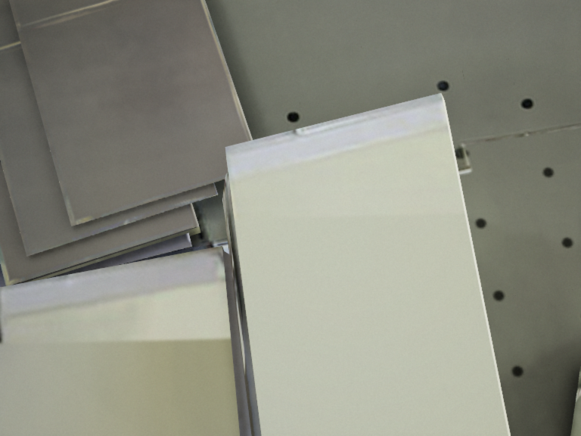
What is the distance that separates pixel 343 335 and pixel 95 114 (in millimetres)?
208

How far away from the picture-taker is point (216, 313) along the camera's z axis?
20.86 inches

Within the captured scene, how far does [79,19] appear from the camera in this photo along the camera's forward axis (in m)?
0.646

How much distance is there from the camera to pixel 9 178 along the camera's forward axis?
0.618 metres

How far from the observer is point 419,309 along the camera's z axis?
490 mm

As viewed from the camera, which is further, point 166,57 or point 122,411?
point 166,57

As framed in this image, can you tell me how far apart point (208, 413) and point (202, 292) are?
0.172 feet

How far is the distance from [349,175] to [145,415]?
5.13 inches

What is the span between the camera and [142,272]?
0.538 m

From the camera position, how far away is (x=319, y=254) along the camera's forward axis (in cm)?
49.9

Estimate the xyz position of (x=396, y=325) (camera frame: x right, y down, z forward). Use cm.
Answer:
(4.1, 4.2, 48.8)

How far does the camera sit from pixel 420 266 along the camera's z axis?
496 mm

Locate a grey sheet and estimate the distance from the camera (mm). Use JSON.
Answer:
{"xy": [18, 163], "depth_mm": 621}

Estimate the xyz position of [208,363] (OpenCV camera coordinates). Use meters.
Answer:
(-0.034, 0.061, 0.522)

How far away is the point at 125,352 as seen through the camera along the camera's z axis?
1.724 ft

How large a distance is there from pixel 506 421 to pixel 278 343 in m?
0.093

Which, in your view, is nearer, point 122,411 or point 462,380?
point 462,380

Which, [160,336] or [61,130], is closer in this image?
[160,336]
